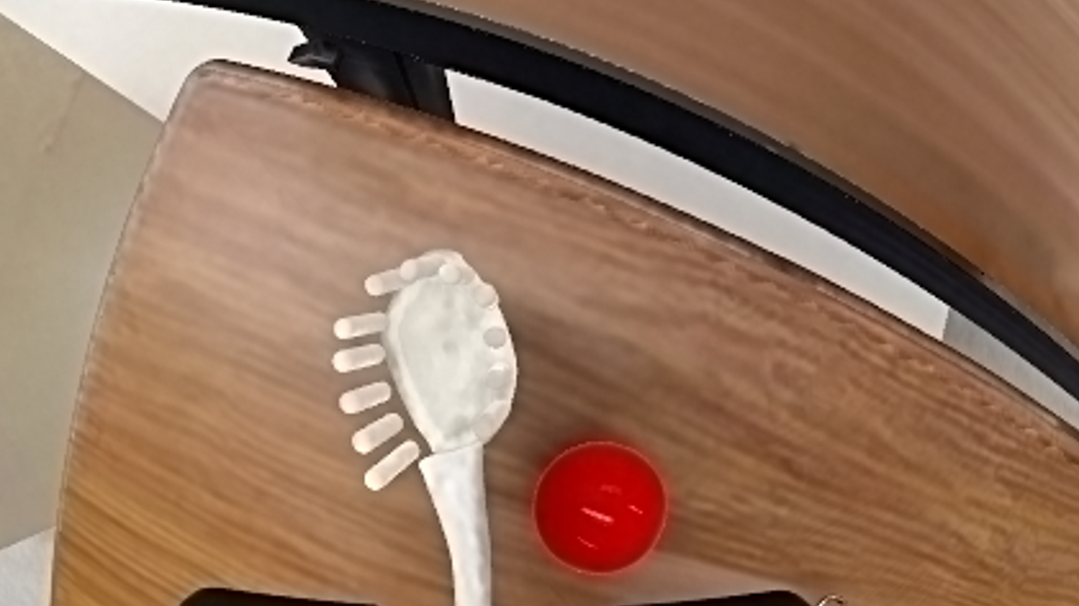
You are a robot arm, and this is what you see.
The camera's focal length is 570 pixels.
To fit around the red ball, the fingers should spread 42 mm.
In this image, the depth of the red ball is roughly 167 mm.
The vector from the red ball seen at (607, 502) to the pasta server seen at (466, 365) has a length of 66 mm.
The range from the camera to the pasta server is 138 mm.
